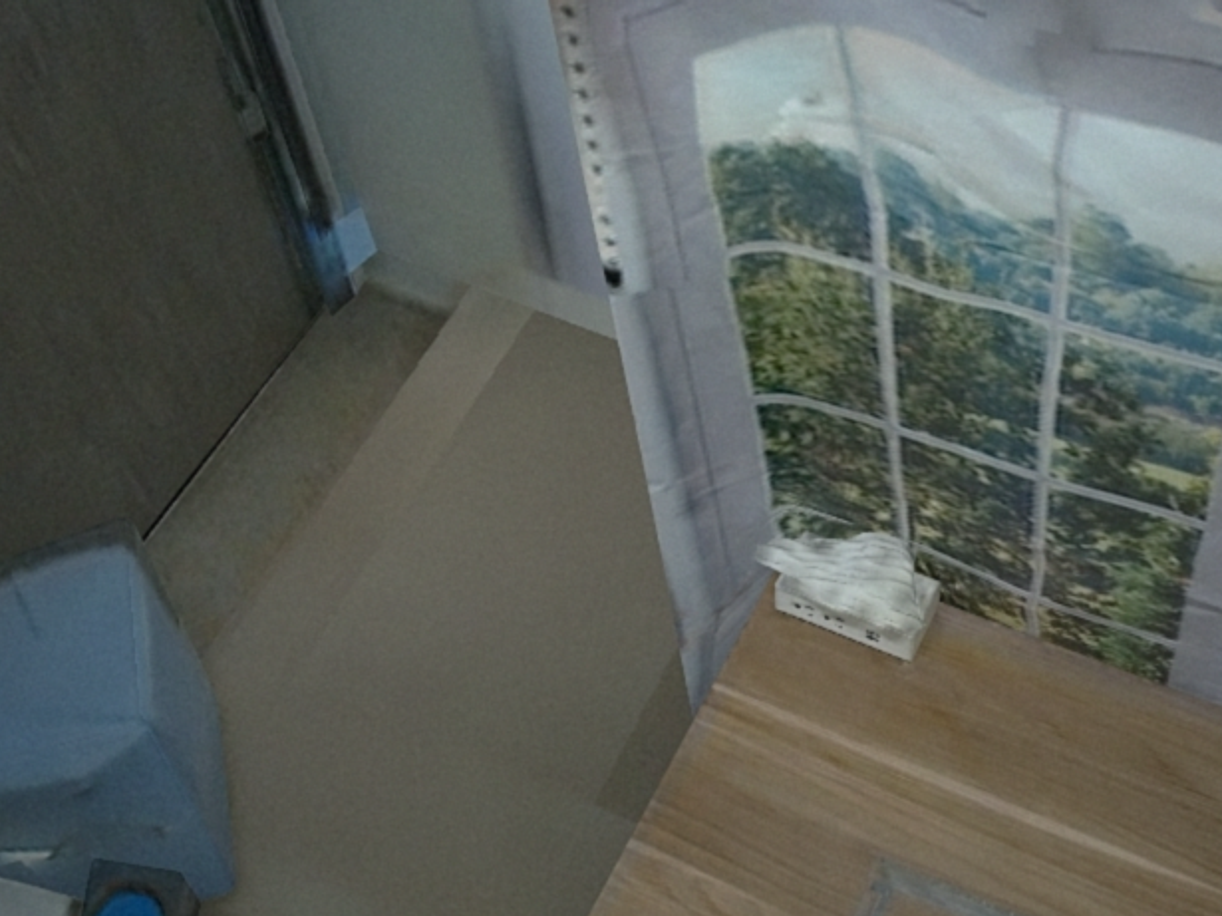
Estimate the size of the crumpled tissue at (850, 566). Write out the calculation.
Actual size ≈ 14.6 cm
Opposite edges: (771, 540), (915, 589)
Apparent size = √((915 - 771)² + (589 - 540)²) = 152 px
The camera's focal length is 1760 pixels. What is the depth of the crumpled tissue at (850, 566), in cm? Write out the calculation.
Distance = focal length × actual size / apparent size = 1760 × 14.6 / 152 = 169.1 cm
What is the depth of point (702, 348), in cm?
141.2
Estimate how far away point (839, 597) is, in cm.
162.1
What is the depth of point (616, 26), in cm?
113.8
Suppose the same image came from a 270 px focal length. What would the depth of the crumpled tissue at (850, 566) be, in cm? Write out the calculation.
Distance = focal length × actual size / apparent size = 270 × 14.6 / 152 = 25.9 cm
